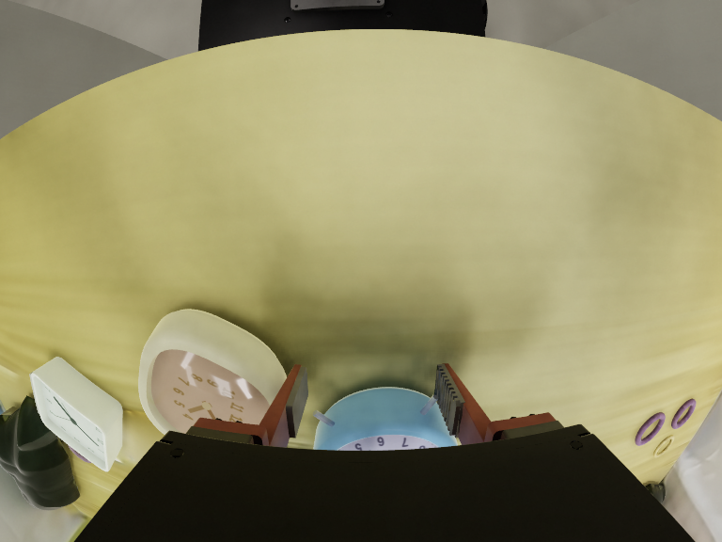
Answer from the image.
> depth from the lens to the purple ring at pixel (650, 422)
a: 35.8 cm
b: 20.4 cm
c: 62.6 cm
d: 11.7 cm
b
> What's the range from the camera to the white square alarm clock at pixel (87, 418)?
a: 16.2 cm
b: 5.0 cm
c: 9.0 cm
a
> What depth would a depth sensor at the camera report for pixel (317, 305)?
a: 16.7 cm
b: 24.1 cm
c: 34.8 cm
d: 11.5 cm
a
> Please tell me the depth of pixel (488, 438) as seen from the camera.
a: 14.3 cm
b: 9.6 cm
b
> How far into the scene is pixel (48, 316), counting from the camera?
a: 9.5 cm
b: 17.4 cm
b
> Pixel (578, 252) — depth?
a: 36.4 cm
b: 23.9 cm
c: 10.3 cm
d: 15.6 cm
d
